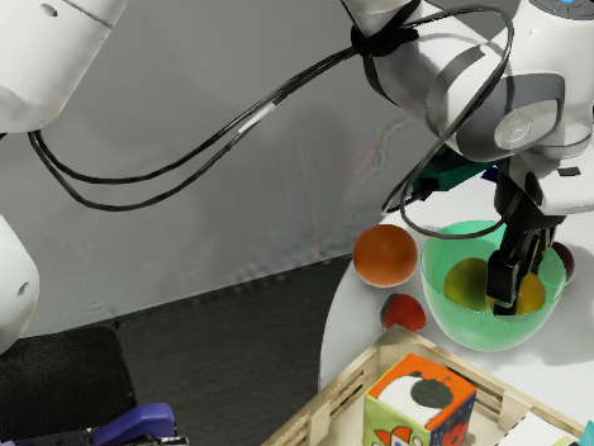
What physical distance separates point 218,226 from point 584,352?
3.704ft

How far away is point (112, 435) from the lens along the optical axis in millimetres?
1319

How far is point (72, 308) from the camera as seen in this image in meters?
2.564

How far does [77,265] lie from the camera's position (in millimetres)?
2509

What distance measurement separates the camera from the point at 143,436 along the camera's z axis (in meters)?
1.373

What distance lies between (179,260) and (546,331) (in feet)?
3.684

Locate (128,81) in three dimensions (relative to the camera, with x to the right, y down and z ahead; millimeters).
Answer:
(-265, -222, 2325)

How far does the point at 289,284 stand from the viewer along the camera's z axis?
2727 mm

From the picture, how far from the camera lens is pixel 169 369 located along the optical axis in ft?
8.343

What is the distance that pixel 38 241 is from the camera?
244.0 centimetres

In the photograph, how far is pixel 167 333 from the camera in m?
2.611

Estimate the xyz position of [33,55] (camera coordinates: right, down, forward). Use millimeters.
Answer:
(-167, -107, 936)

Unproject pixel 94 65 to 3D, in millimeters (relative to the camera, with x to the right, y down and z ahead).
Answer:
(-313, -243, 2278)

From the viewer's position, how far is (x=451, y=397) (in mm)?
1383
